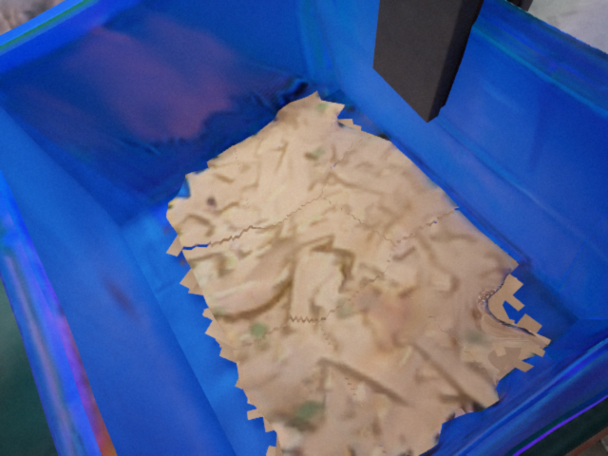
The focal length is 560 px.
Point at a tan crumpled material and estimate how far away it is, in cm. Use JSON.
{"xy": [340, 246], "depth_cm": 14.9}
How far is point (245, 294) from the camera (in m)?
0.15
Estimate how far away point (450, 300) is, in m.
0.14
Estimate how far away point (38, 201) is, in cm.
12.4
